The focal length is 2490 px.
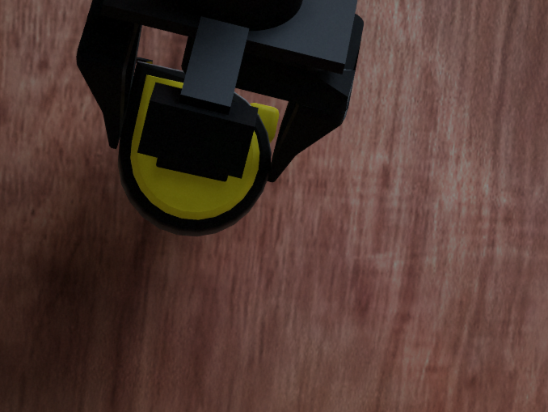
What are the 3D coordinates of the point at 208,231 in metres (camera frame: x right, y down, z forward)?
(-0.029, 0.011, 1.104)

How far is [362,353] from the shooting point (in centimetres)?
114.6

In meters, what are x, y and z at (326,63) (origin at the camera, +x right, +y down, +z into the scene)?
(0.022, -0.058, 1.020)

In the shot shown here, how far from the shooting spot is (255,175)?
3.601ft

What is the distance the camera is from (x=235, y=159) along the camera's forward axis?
97.0 centimetres

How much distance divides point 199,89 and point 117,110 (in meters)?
0.105

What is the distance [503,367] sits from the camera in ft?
3.768

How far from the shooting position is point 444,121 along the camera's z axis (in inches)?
45.62

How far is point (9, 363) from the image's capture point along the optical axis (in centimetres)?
113.7

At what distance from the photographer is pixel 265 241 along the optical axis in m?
1.149

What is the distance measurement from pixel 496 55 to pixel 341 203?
0.330 ft

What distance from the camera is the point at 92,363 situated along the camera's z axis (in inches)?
44.83

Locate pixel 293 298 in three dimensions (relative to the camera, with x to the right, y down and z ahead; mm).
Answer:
(9, 42, 1147)

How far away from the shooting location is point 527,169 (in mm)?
1159
